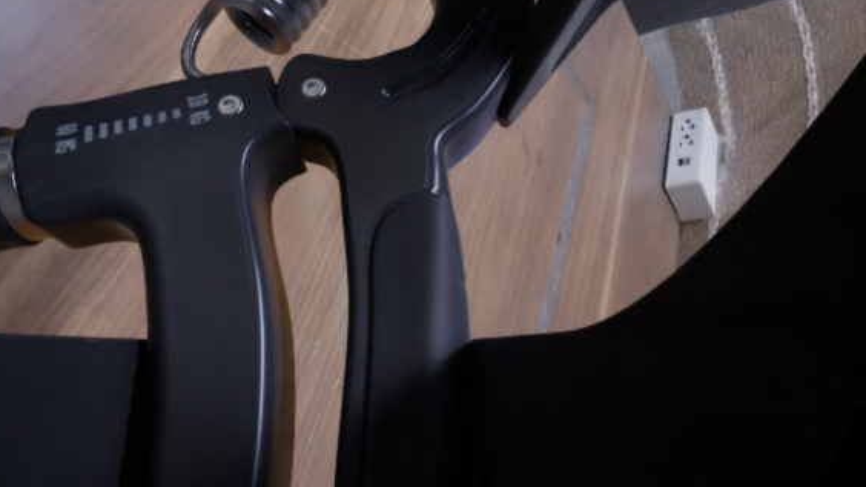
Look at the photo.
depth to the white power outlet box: 82.1 cm.
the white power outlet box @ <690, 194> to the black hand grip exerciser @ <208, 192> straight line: 83.6 cm.
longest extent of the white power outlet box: 15.2 cm.
